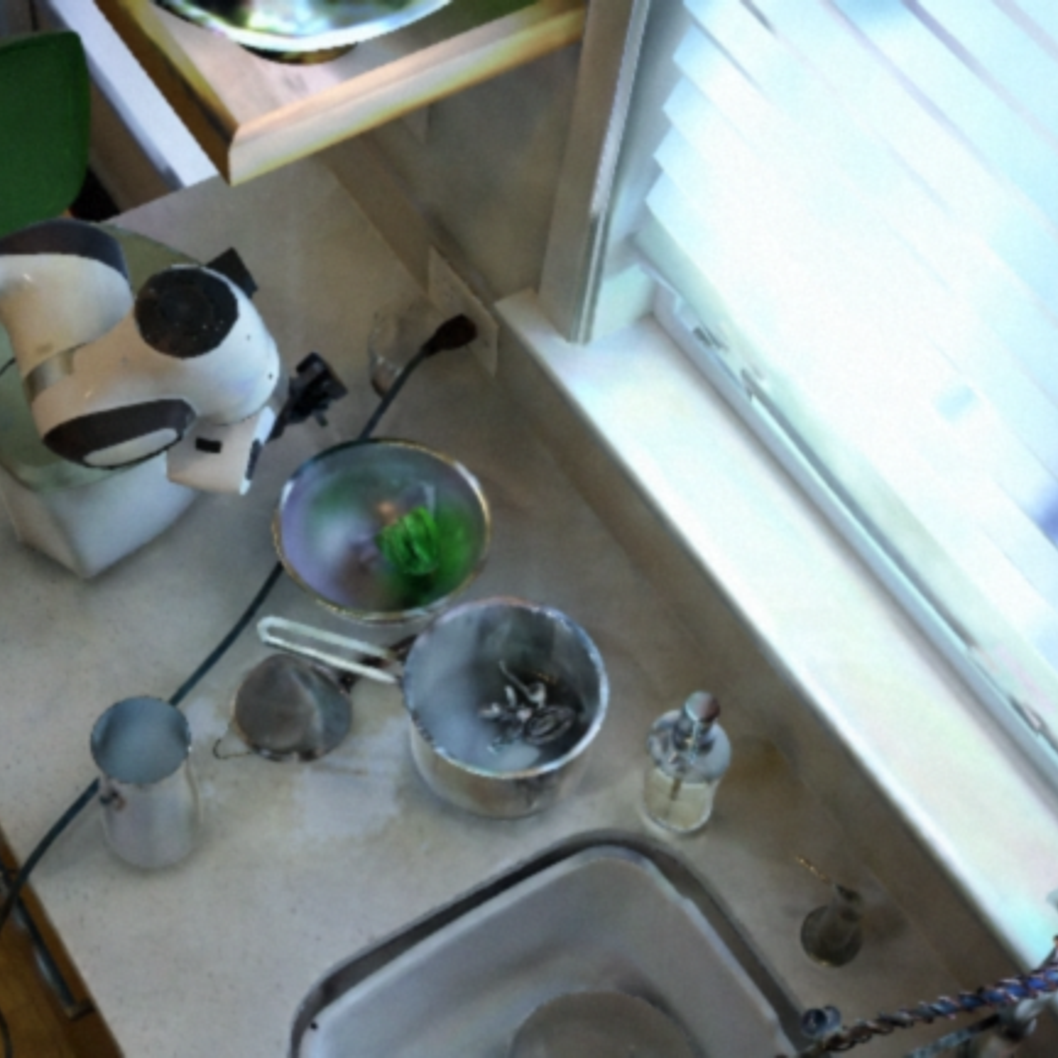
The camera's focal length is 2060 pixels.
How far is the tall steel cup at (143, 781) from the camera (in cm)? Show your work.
Real size ≈ 8.0 cm
Edge pixels: (98, 789), (195, 774)
Size in pixels = sqrt((195 - 98)^2 + (789 - 774)^2) = 98 px
Depth = focal length * real size / size in pixels = 2060 * 8.0 / 98 = 168.2 cm
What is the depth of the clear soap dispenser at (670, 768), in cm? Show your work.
Real size ≈ 6.2 cm
Edge pixels: (644, 760), (717, 784)
Size in pixels = sqrt((717 - 644)^2 + (784 - 760)^2) = 77 px
Depth = focal length * real size / size in pixels = 2060 * 6.2 / 77 = 165.9 cm
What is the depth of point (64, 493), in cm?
177.8
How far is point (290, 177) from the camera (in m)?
2.199
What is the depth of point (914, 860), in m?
1.686
